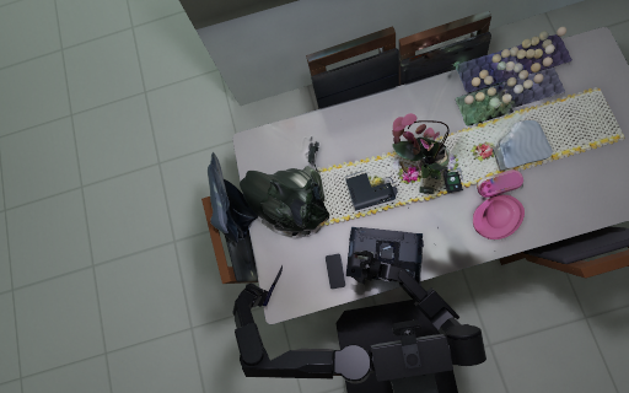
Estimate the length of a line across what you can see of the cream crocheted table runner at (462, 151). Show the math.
True size ~ 28.3 cm
Edge pixels: (456, 131), (472, 184)
Apparent size = sqrt((472 - 456)**2 + (184 - 131)**2) = 55 px
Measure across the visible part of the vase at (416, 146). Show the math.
True size ~ 23.4 cm
Edge pixels: (392, 146), (444, 146)
Apparent size = 444 - 392 = 52 px
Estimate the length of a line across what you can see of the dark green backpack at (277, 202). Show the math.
True size ~ 36.5 cm
Edge pixels: (254, 213), (321, 184)
Apparent size = sqrt((321 - 254)**2 + (213 - 184)**2) = 73 px
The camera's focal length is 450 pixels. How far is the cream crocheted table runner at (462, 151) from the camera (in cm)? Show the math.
Distance = focal length * true size / apparent size = 450 * 28.3 / 55 = 231.5 cm
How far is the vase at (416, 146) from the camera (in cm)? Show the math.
Distance = focal length * true size / apparent size = 450 * 23.4 / 52 = 202.5 cm
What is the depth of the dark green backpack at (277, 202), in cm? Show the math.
Distance = focal length * true size / apparent size = 450 * 36.5 / 73 = 225.0 cm
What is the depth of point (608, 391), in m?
2.60
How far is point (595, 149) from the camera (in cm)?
218.7
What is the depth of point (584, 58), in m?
2.31
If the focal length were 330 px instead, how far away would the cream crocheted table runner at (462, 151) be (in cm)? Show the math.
Distance = focal length * true size / apparent size = 330 * 28.3 / 55 = 169.8 cm
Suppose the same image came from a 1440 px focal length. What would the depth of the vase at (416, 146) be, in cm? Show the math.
Distance = focal length * true size / apparent size = 1440 * 23.4 / 52 = 648.0 cm
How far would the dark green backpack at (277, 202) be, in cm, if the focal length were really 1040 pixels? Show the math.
Distance = focal length * true size / apparent size = 1040 * 36.5 / 73 = 520.0 cm
